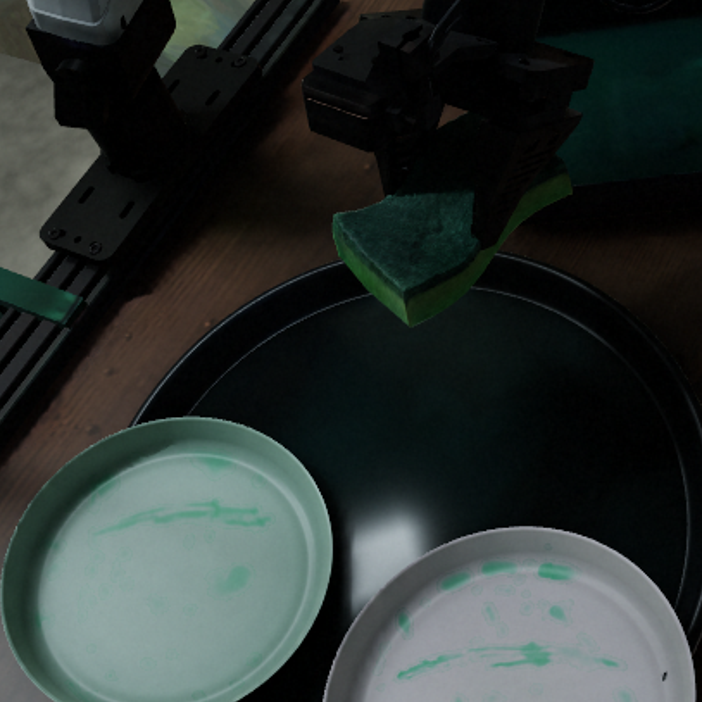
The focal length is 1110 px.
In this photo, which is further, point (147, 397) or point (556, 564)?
point (147, 397)

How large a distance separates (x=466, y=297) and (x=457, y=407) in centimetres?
8.1

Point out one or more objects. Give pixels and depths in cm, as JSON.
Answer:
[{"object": "white plate", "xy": [506, 651], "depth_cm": 56.7}]

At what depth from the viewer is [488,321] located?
0.694 meters

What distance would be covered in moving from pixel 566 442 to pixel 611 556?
0.293 ft

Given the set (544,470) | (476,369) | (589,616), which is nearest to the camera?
(589,616)

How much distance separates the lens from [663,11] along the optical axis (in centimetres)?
77.9

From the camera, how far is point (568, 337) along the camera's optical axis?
67.1 centimetres

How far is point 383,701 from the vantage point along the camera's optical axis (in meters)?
0.575

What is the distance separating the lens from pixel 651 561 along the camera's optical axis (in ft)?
1.913

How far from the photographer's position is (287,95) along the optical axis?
86.2cm

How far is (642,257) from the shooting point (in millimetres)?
691

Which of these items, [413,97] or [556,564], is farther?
[556,564]

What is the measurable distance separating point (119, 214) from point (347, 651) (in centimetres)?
36.1

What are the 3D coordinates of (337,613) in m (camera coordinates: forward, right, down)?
(0.618, -0.007, 0.145)

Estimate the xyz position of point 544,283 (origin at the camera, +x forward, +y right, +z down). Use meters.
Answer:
(0.681, 0.119, -0.042)

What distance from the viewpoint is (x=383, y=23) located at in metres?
0.503

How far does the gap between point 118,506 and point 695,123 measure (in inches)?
17.36
